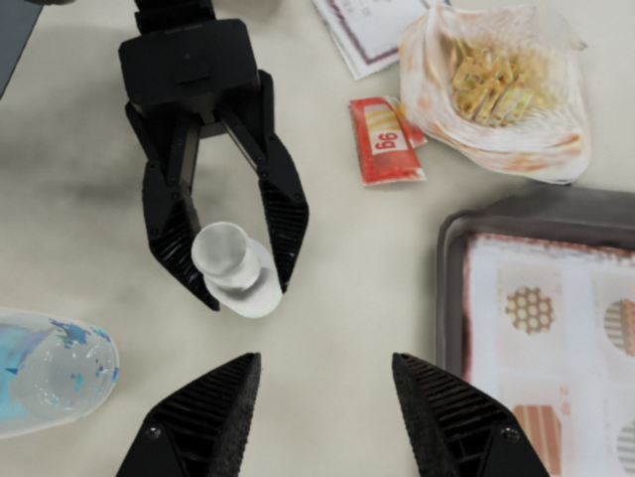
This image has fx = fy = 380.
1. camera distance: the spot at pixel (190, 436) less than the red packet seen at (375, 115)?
Yep.
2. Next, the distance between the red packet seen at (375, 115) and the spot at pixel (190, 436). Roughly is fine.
About 29 centimetres.
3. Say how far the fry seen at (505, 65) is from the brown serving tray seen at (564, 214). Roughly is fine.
About 13 centimetres.
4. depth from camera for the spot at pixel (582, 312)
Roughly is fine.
About 28 centimetres.
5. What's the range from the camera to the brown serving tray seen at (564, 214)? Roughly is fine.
About 29 centimetres.
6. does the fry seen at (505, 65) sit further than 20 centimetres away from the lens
Yep.
